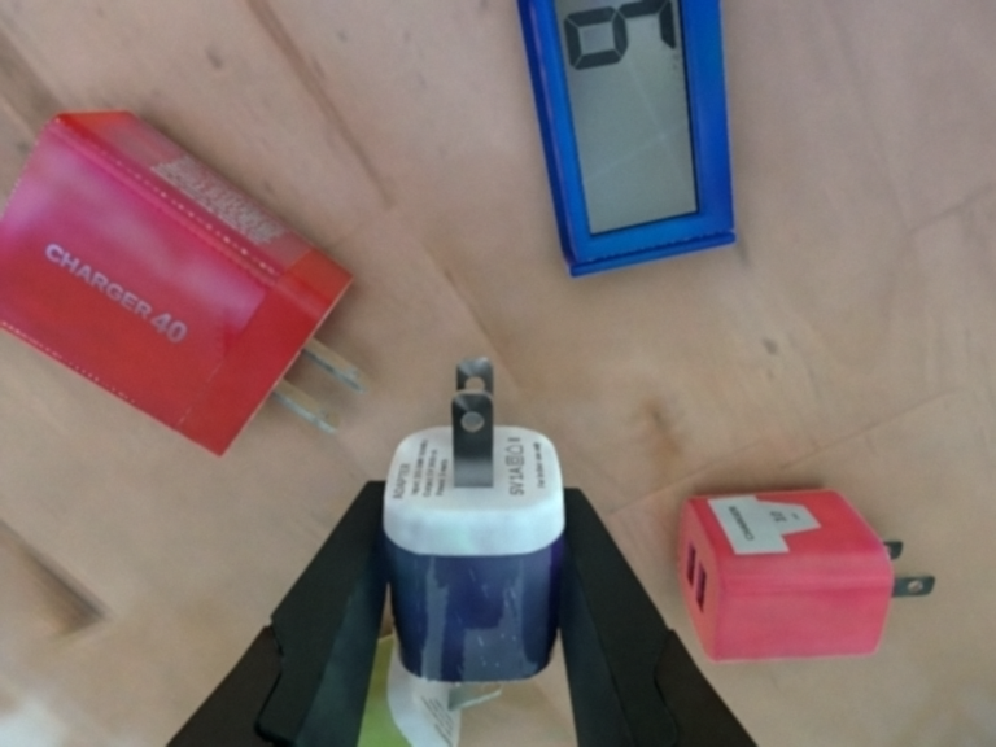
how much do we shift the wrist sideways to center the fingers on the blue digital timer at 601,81 2.3 centimetres right
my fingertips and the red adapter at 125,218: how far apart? Around 8.2 centimetres
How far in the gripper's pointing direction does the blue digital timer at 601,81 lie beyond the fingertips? Around 4.4 centimetres
